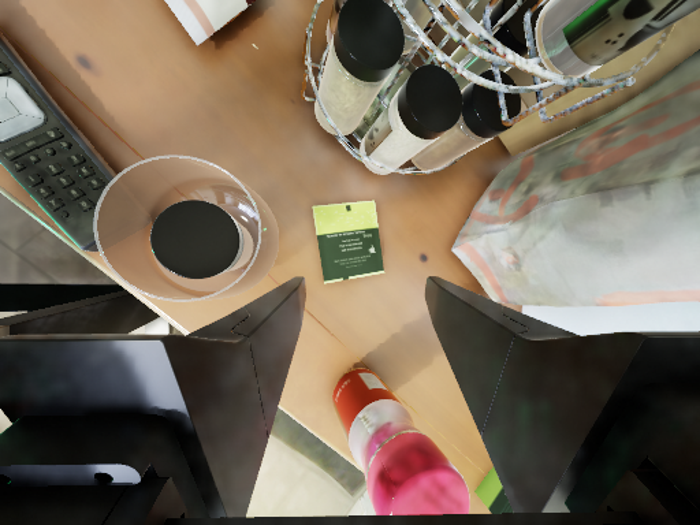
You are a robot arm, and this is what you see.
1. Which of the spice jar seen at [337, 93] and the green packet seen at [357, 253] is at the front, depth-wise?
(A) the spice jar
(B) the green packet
(A) the spice jar
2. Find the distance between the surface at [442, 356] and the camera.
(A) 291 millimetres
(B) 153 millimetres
(A) 291 millimetres
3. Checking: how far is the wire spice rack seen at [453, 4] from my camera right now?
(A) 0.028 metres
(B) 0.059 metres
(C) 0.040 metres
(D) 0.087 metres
(D) 0.087 metres
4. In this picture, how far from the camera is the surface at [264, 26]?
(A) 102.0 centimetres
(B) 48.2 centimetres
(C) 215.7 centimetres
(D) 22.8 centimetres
(D) 22.8 centimetres
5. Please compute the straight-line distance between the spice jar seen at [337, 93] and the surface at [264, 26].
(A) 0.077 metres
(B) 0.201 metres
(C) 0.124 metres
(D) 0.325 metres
(C) 0.124 metres
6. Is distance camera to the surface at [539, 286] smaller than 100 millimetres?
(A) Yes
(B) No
(B) No
